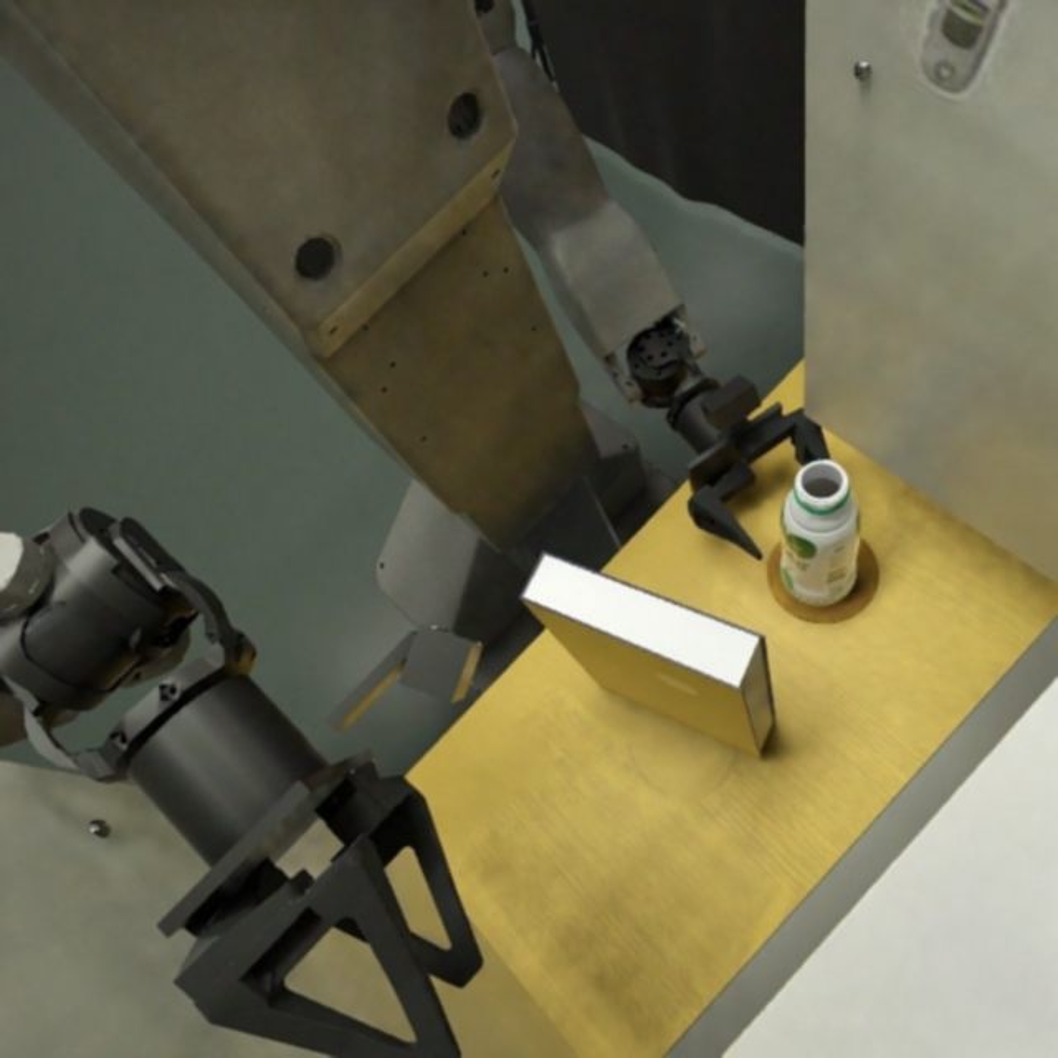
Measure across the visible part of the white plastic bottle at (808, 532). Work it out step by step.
Real size ≈ 6.1 cm
Edge pixels: (780, 532), (861, 532)
Size in the image = 861 - 780 = 81 px
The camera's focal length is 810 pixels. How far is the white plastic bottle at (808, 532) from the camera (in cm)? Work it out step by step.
Depth = focal length * real size / size in the image = 810 * 6.1 / 81 = 61.0 cm
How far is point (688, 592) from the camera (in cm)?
80.5
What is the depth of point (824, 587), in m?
0.712
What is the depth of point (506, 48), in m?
0.730
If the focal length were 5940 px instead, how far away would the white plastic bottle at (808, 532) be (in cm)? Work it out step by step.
Depth = focal length * real size / size in the image = 5940 * 6.1 / 81 = 447.3 cm
